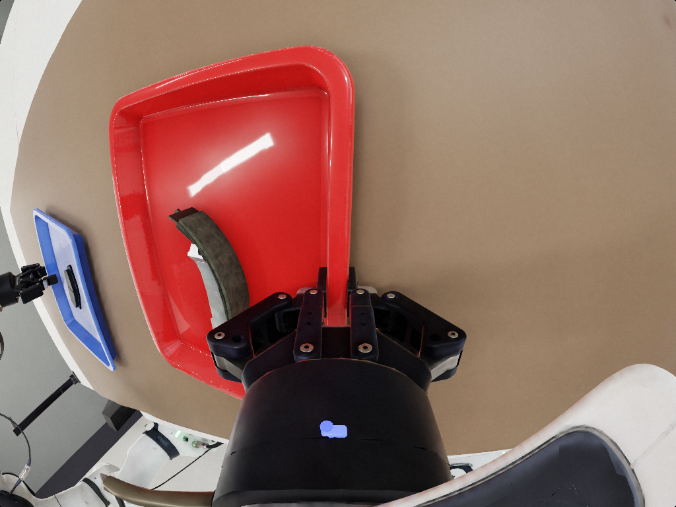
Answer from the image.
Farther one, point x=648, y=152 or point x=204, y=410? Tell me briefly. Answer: Checking point x=648, y=152 against point x=204, y=410, the farther from the camera turns out to be point x=204, y=410.
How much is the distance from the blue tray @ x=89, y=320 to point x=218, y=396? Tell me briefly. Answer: The direct distance between the blue tray @ x=89, y=320 and point x=218, y=396 works out to 39.6 cm.
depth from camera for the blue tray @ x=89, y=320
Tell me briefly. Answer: The blue tray @ x=89, y=320 sits 47.2 cm from the camera.
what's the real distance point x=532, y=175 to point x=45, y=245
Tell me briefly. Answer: Straight-line distance, point x=532, y=175 to point x=45, y=245: 83.2 cm.
